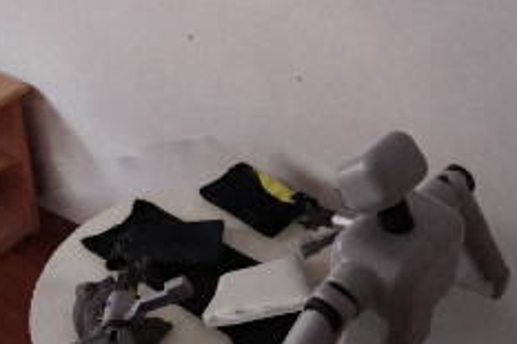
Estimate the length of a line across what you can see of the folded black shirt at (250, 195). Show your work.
Physical size ≈ 23.9 cm
Edge pixels: (220, 177), (292, 221)
Size in the image = √((292 - 220)² + (221 - 177)²) = 84 px
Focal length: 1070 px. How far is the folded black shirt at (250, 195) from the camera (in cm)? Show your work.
Distance from the camera = focal length × physical size / size in the image = 1070 × 23.9 / 84 = 304.4 cm
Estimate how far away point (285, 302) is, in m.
2.602
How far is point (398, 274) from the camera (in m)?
2.087
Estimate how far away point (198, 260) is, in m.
2.681
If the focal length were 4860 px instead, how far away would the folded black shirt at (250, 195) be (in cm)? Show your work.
Distance from the camera = focal length × physical size / size in the image = 4860 × 23.9 / 84 = 1382.8 cm
